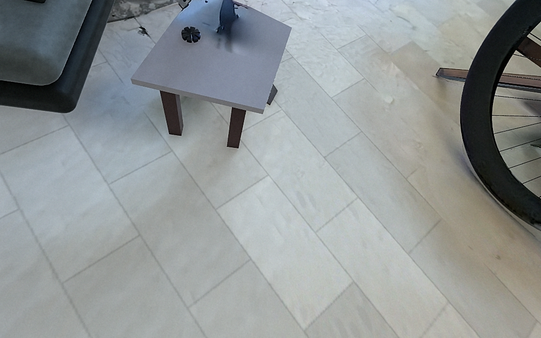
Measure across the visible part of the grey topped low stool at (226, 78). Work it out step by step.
True size ≈ 22.3 cm
Opposite edges: (155, 43), (267, 99)
Size in pixels = √((267 - 155)² + (99 - 43)²) = 125 px
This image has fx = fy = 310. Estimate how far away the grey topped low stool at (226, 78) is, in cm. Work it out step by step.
Depth = focal length × true size / size in pixels = 310 × 22.3 / 125 = 55.3 cm
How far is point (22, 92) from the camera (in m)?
0.581
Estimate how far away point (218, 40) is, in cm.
57.5
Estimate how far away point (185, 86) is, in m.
0.520
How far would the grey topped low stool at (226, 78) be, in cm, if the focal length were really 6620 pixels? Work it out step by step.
Depth = focal length × true size / size in pixels = 6620 × 22.3 / 125 = 1181.0 cm
